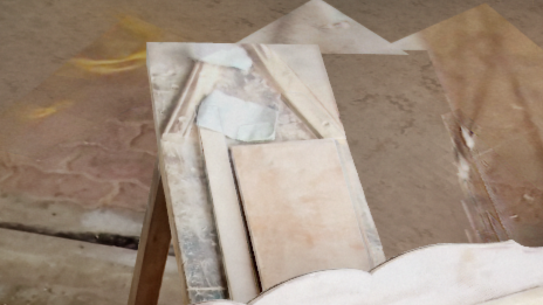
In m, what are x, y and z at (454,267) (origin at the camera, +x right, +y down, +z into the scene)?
(0.227, 0.142, 1.957)

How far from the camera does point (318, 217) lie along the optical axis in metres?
2.218

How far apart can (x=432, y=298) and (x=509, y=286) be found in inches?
4.92

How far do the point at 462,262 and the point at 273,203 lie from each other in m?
0.368

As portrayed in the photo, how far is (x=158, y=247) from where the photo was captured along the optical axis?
2.523 meters

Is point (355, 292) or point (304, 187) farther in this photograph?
point (304, 187)

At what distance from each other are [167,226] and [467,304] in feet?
2.082

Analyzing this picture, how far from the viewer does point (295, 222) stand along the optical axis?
7.231ft

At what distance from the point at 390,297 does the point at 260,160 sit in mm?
451

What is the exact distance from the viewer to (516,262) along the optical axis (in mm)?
2015

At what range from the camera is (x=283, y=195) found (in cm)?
225.4

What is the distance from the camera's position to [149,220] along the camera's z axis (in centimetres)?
249.7

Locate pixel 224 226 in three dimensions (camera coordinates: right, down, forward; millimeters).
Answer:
(-66, 103, 2200)

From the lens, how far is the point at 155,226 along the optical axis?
2.488 m

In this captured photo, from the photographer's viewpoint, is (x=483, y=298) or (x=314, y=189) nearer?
(x=483, y=298)

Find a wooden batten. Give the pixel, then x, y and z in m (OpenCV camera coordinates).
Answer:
(242,265), at (-0.039, 0.154, 2.133)

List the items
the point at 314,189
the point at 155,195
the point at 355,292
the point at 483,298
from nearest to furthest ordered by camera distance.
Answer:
the point at 355,292, the point at 483,298, the point at 314,189, the point at 155,195

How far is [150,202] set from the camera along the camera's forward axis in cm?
249.7
